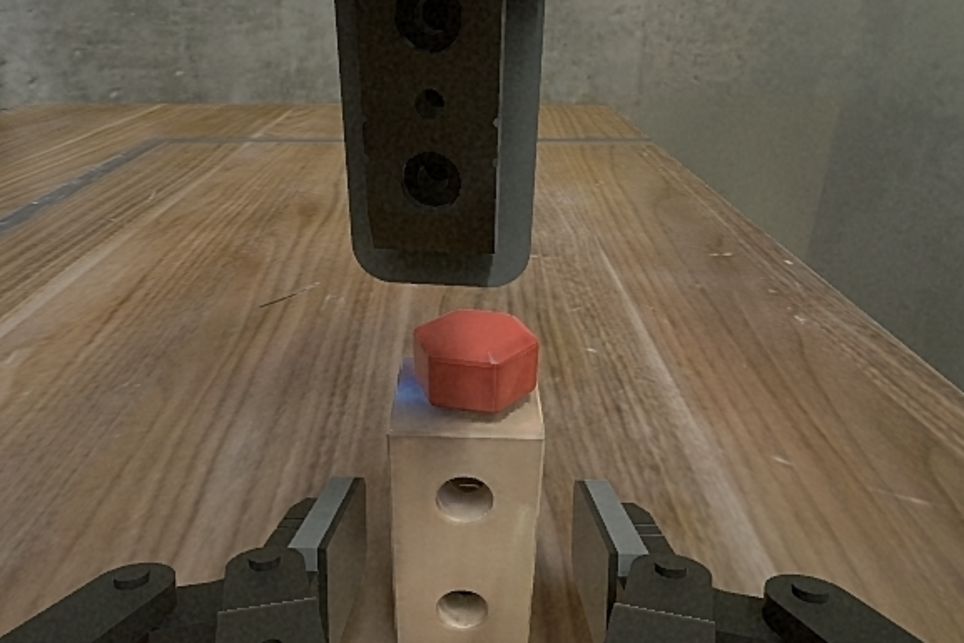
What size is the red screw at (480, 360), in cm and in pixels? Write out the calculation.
Real size ≈ 2.5 cm
Endpoints: (413, 360), (537, 360)
Apparent size = 537 − 413 = 124 px
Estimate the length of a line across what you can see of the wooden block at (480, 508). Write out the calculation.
Real size ≈ 3.0 cm
Endpoints: (389, 505), (539, 510)
Apparent size = √((539 − 389)² + (510 − 505)²) = 150 px
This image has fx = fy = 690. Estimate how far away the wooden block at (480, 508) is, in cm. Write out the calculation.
Depth = focal length × real size / apparent size = 690 × 3.0 / 150 = 13.8 cm
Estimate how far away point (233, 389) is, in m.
0.26
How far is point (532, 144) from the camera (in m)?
0.08
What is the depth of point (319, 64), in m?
0.86
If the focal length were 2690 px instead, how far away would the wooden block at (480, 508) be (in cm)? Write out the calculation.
Depth = focal length × real size / apparent size = 2690 × 3.0 / 150 = 53.8 cm
